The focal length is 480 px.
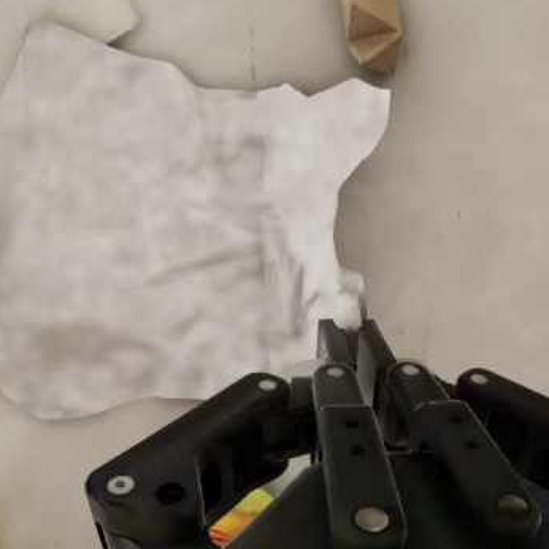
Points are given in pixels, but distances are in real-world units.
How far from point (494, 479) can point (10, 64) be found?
0.259 metres

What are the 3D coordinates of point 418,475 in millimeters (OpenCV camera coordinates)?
(29, 39, 88)

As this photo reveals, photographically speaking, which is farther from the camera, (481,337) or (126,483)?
(481,337)

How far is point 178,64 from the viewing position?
208 mm

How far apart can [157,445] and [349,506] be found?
0.138ft

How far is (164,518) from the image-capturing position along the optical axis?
0.073 meters

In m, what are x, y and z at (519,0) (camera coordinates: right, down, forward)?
(0.129, -0.146, 0.204)

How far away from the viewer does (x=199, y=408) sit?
106 millimetres

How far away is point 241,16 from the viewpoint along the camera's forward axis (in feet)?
0.671

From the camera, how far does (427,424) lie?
9.5cm

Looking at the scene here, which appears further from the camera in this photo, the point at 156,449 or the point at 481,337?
the point at 481,337

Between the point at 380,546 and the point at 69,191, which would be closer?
the point at 380,546

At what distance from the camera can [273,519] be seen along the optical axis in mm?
76

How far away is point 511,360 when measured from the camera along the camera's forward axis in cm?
24.1

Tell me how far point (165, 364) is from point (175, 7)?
6.85 inches

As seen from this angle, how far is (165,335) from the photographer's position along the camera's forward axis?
0.744ft

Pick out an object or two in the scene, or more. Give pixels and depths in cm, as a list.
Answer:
- white tissue (199, 235): 21.2 cm
- pale rounded slab (107, 21): 20.0 cm

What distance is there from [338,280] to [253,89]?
4.08 inches
